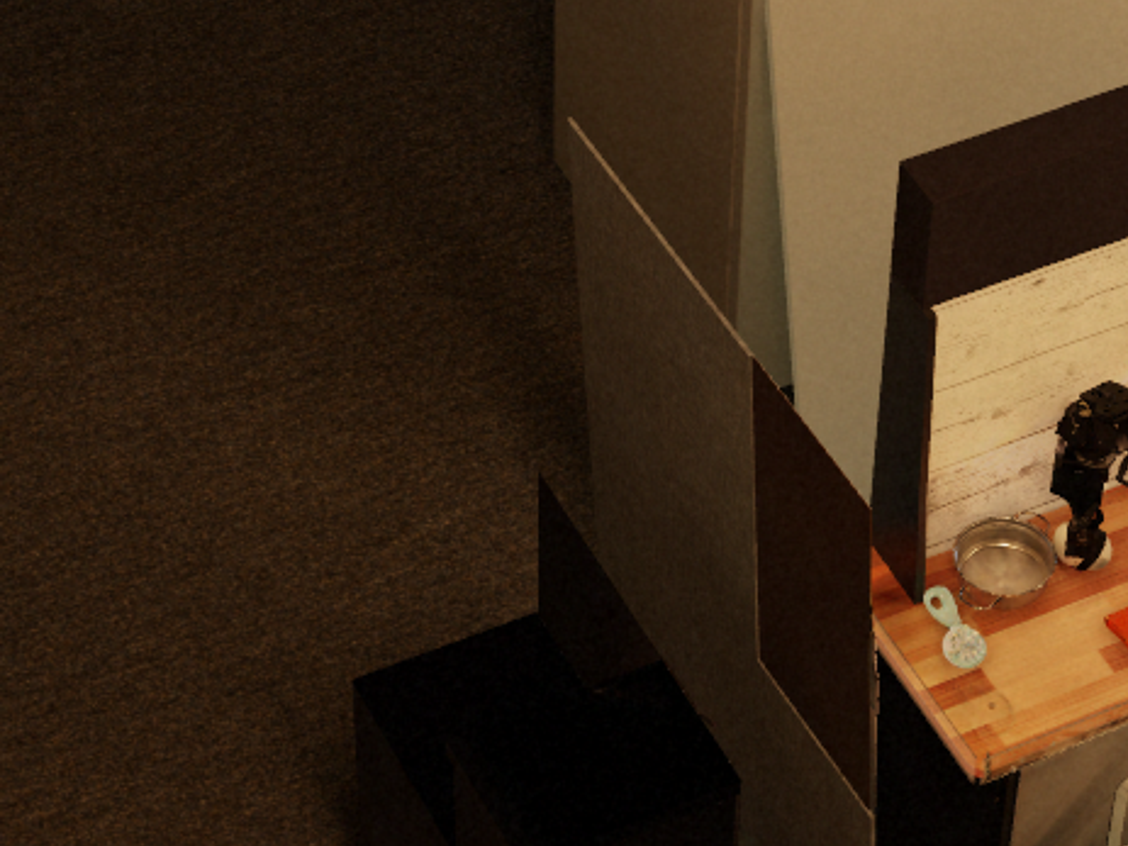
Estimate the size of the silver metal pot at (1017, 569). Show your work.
True size ≈ 9.3 cm
Edge pixels: (957, 570), (1057, 555)
Size in pixels = sqrt((1057 - 957)^2 + (570 - 555)^2) = 101 px
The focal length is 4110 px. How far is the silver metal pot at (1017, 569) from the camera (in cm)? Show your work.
Depth = focal length * true size / size in pixels = 4110 * 9.3 / 101 = 378.4 cm
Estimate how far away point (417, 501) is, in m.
4.518
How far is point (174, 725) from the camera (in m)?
4.289
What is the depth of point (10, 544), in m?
4.449
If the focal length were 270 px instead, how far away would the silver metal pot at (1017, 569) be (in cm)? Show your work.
Depth = focal length * true size / size in pixels = 270 * 9.3 / 101 = 24.9 cm
